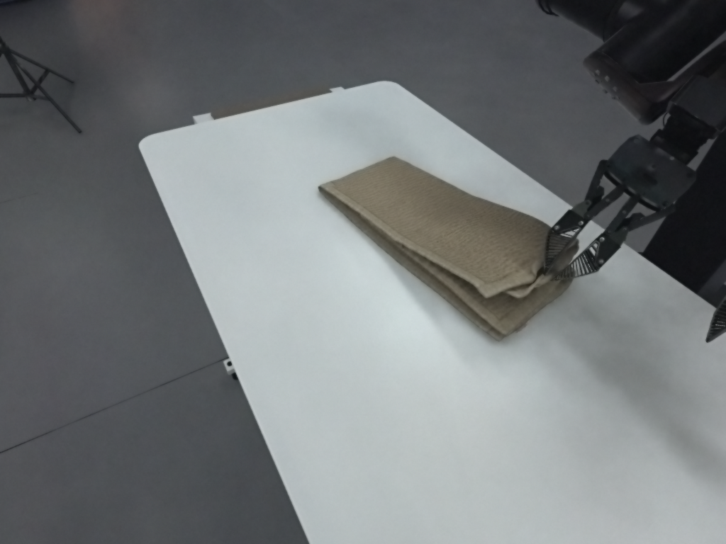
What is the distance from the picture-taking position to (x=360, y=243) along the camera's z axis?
0.687 metres

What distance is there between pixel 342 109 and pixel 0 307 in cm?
146.0

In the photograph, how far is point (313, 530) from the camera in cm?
41.6

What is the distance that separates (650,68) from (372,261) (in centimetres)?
39.8

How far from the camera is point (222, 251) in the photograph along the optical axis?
2.200ft

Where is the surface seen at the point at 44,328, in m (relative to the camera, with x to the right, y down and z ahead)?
(-1.087, 0.192, 1.528)

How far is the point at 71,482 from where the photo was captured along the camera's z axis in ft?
3.906

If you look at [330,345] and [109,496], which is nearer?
[330,345]

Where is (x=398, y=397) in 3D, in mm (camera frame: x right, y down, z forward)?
(40, 143, 510)

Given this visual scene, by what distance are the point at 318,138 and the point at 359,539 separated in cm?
71.4

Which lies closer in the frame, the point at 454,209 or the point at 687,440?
the point at 687,440

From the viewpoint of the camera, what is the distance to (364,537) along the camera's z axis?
16.22 inches

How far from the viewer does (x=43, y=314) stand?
156.9 cm

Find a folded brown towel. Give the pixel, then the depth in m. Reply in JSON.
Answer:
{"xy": [470, 231], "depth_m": 0.629}

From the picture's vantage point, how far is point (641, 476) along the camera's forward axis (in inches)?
17.87

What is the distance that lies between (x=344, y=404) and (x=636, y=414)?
326 millimetres

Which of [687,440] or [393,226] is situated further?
[393,226]

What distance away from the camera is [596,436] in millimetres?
482
